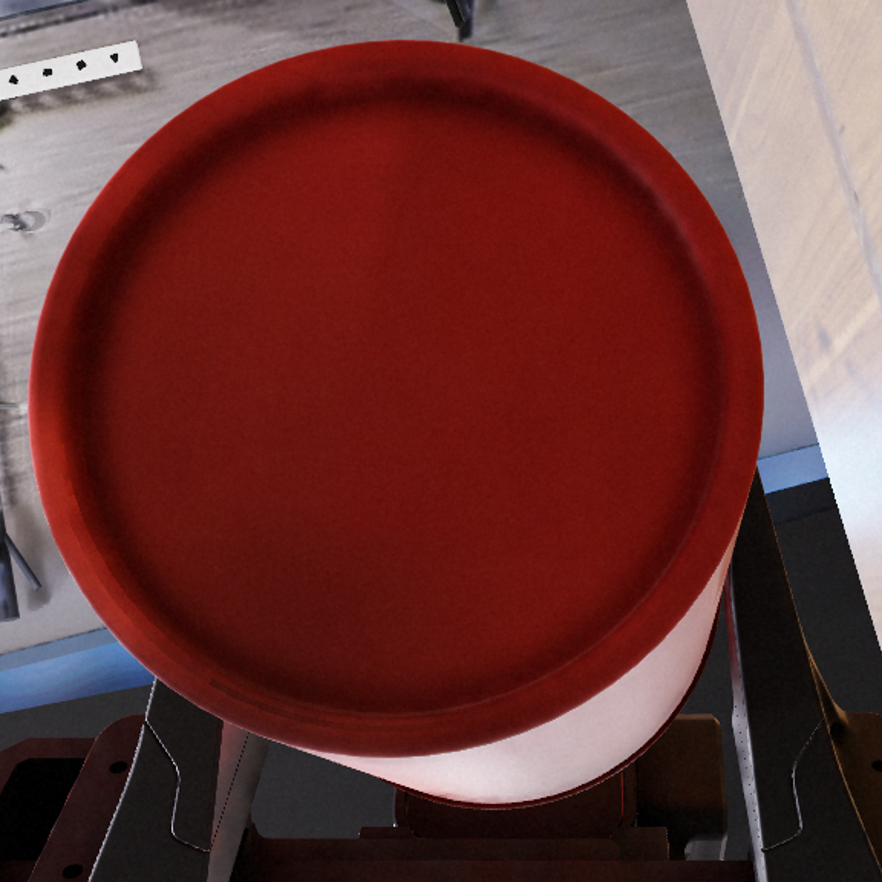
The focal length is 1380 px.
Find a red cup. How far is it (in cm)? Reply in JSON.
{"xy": [429, 310], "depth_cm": 9.9}
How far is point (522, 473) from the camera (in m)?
0.096
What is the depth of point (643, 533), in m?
0.096
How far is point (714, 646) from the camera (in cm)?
200.6
